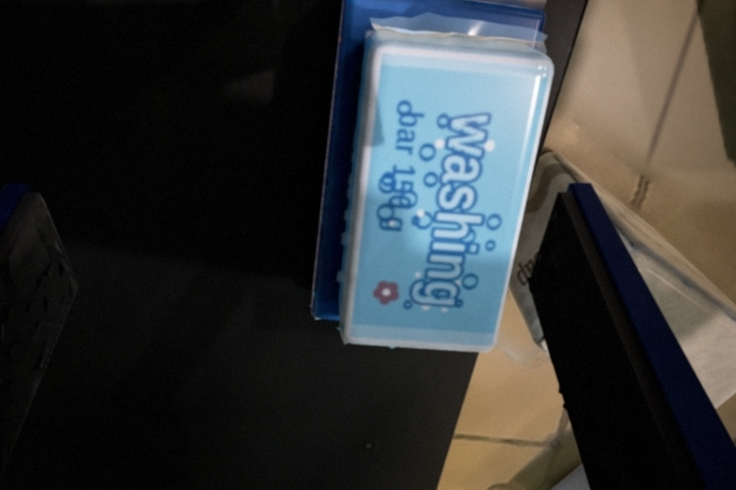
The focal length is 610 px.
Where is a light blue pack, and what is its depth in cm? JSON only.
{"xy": [452, 172], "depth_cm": 17.3}
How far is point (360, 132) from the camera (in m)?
0.173
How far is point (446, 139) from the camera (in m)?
0.170
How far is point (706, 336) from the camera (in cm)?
23.8
